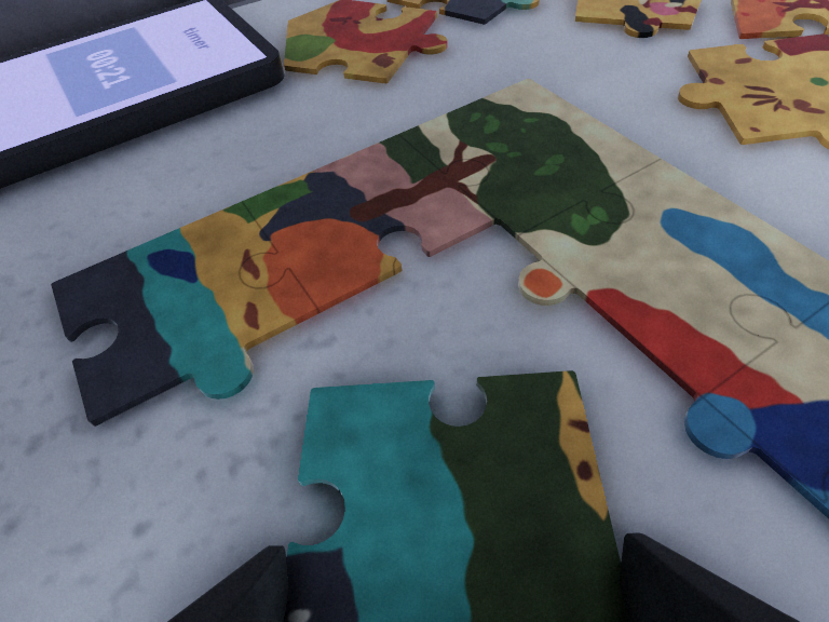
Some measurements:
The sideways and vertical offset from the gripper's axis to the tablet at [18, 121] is 14.5 cm to the left and 7.9 cm up.
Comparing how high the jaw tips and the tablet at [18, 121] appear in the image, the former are lower.
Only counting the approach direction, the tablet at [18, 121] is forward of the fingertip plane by 12.3 cm.
